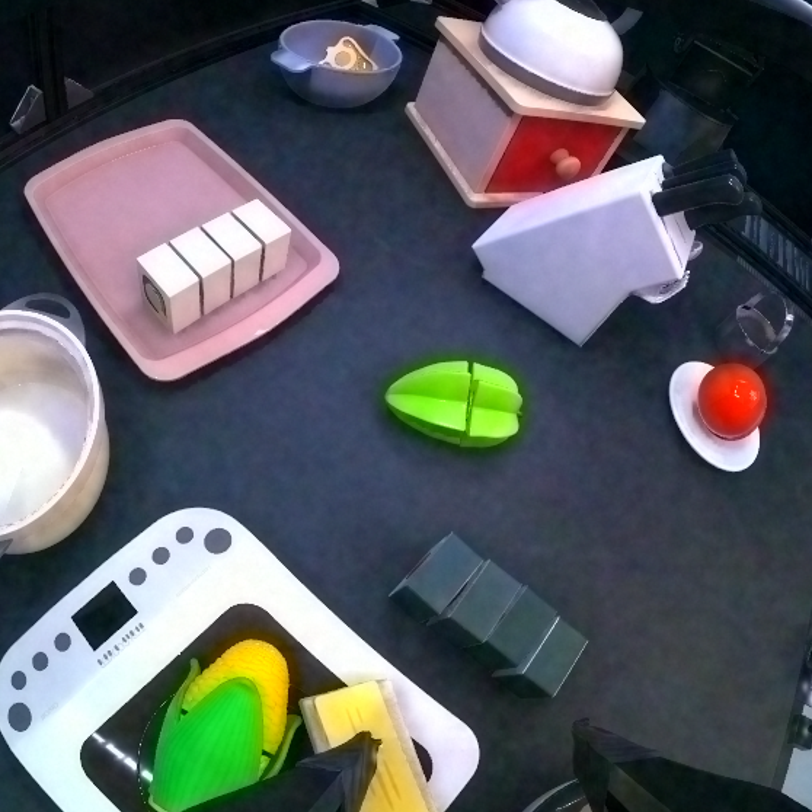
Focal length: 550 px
Operator: Does the hand have to go higher or lower in its camera image to point at the pink tray at 99,189?
A: up
B: down
Robot: A
Operator: From fingertips to the wooden box at 501,127, what's the distance?
A: 266 mm
B: 395 mm
Robot: B
Operator: Are the gripper fingertips closer than 200 mm to the white round pot at 8,383?
A: Yes
B: No
Robot: B
Operator: Distance from the jaw tips to the pink tray at 99,189 along the approach axis?
A: 379 mm
B: 212 mm
Robot: B
Operator: side-to-side offset of the pink tray at 99,189 from fingertips
A: right: 263 mm
B: left: 263 mm
Robot: B
Operator: Could you tell me how far to the left or right point 499,278 is from the fingers?
A: right: 27 mm
B: left: 27 mm
Robot: A
